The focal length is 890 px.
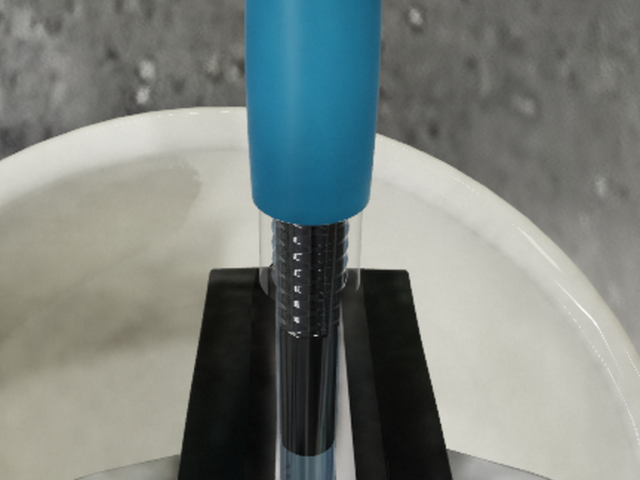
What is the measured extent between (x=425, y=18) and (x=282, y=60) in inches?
4.88

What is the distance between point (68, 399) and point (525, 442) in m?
0.09

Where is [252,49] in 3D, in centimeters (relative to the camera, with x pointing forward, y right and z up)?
(7.2, -0.5, 1.5)

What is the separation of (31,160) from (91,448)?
7.6 cm

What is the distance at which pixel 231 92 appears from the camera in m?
0.18

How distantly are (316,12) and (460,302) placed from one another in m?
0.09

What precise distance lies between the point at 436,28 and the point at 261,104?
4.80 inches

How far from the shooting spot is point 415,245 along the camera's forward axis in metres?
0.14

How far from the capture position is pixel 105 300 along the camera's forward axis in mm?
168

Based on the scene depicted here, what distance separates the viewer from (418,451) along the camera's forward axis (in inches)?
2.66

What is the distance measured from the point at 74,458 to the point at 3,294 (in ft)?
0.14

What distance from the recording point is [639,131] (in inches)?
7.40

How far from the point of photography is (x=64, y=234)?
0.471 ft

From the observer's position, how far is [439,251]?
14.1 cm

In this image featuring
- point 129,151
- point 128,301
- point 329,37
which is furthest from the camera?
point 128,301

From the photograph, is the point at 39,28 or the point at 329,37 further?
the point at 39,28

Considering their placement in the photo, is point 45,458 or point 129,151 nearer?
point 129,151

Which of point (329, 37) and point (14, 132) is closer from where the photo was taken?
point (329, 37)

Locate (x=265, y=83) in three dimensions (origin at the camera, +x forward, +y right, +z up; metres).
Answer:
(0.072, -0.004, 0.013)

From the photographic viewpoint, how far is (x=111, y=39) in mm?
184

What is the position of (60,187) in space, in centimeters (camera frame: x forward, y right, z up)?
(12.4, -3.7, 0.7)

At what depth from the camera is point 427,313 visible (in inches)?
6.46

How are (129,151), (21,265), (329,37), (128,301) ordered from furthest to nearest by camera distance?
1. (128,301)
2. (21,265)
3. (129,151)
4. (329,37)
